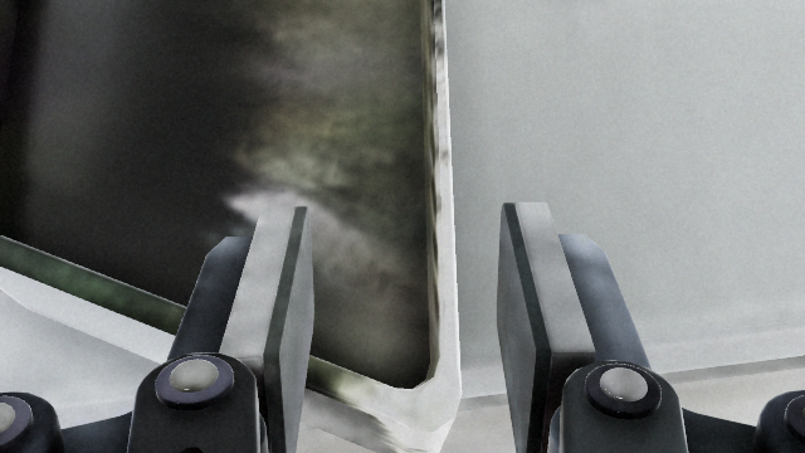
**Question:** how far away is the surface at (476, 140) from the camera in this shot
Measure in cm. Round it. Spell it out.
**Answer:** Twenty-four centimetres.

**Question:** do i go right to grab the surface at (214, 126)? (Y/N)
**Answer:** N.

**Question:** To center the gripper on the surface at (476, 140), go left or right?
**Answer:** Right.

